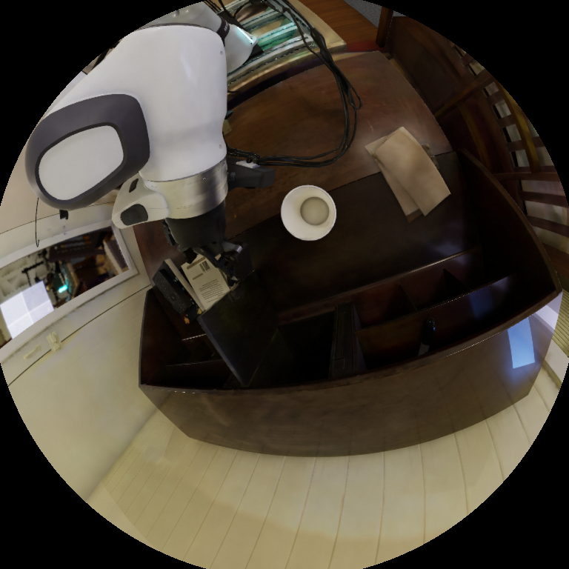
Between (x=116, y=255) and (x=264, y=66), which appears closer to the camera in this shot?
(x=264, y=66)

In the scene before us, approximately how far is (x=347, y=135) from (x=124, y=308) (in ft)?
3.871

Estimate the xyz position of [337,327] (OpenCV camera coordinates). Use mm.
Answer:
(102, 82, 377)

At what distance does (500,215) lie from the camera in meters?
0.207

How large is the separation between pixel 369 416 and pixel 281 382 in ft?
0.820

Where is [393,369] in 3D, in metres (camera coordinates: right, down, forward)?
(0.134, 0.105, 0.212)

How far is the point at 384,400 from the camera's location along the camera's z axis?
0.229 meters

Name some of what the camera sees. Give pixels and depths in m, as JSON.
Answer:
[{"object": "beige folded sheet", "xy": [410, 161], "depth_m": 0.300}, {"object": "remote control", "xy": [166, 287], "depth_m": 0.525}, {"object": "dark cabinet door", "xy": [244, 324], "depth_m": 0.378}]

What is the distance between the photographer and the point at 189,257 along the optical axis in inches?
12.88

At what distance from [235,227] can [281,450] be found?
0.544 metres

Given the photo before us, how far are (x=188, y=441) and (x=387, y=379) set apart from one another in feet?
2.464

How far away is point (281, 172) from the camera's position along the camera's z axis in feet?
1.301

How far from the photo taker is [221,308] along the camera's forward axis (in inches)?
13.18

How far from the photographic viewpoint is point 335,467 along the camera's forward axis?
1.055 feet

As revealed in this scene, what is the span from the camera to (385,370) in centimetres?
21.6

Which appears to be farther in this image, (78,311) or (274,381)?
(78,311)

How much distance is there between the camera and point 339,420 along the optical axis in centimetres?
26.7

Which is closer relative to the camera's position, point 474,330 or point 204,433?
point 474,330
